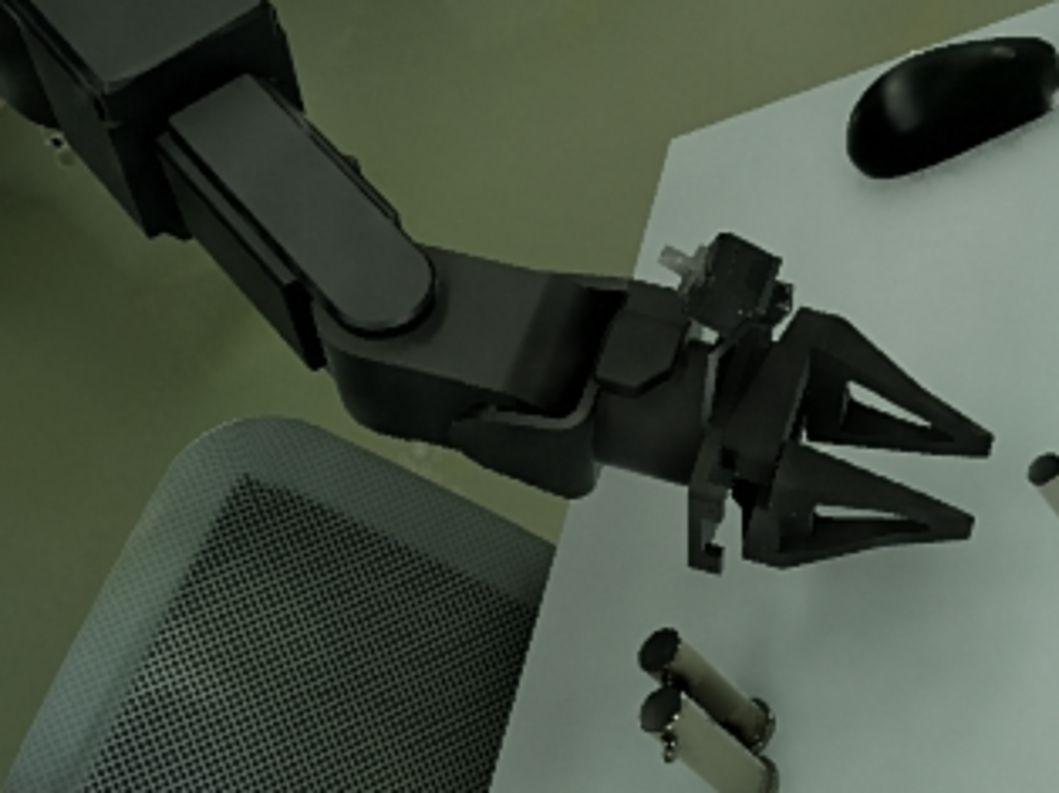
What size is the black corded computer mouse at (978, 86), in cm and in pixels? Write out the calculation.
True span ≈ 11.4 cm
Endpoints: (847, 143), (1058, 52)
Apparent span = √((1058 − 847)² + (143 − 52)²) = 230 px
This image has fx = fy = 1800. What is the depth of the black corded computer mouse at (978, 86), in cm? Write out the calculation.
Distance from the camera = focal length × true span ÷ apparent span = 1800 × 11.4 ÷ 230 = 89.2 cm
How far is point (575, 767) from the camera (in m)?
0.779
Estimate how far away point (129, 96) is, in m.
0.729
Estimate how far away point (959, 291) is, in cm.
83.4
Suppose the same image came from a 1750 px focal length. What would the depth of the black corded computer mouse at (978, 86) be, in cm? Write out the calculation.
Distance from the camera = focal length × true span ÷ apparent span = 1750 × 11.4 ÷ 230 = 86.7 cm
